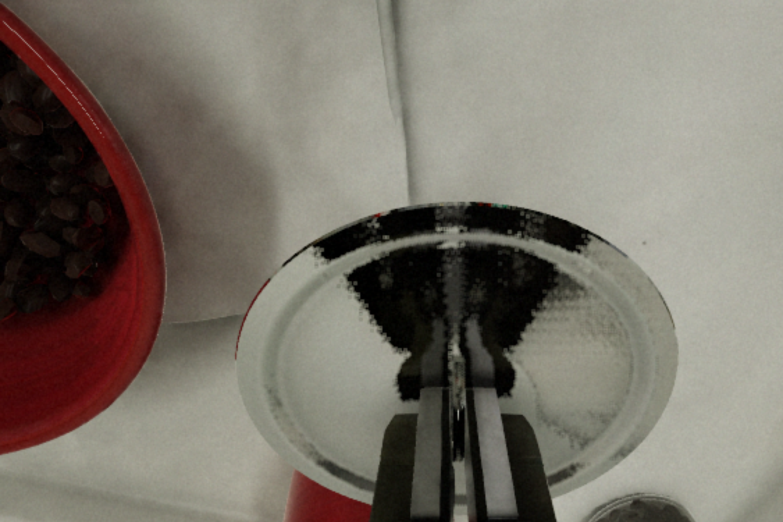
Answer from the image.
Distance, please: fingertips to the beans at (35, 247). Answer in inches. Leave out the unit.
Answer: 6.4
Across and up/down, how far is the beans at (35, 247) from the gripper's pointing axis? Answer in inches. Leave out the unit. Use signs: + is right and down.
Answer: [-5.6, -0.5]
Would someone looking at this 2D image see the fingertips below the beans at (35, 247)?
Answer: yes
